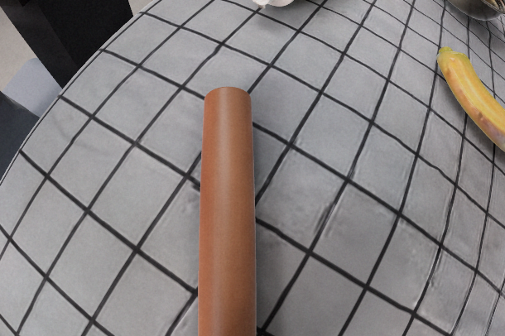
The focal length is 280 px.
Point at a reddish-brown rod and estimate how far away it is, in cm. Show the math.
Position in the image: (232, 257)
Endpoints: (198, 261), (255, 261)
Span in the image = 255 - 198 = 57 px
Physical span: about 2.5 cm
Distance = focal length * physical span / span in the image = 280 * 2.5 / 57 = 12.3 cm
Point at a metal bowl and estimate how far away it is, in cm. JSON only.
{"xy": [478, 2], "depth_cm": 17.2}
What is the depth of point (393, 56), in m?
0.179
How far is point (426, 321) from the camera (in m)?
0.125
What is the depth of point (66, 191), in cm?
14.7
